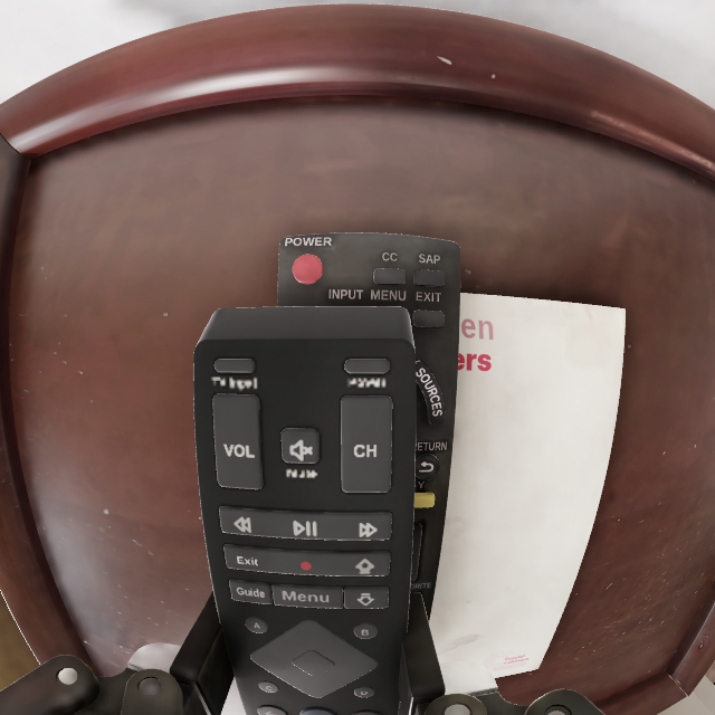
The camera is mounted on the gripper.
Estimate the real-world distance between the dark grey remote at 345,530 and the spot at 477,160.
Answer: It comes to 13.3 centimeters.
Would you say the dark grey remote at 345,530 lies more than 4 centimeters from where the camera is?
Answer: Yes.
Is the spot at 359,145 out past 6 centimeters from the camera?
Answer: Yes.
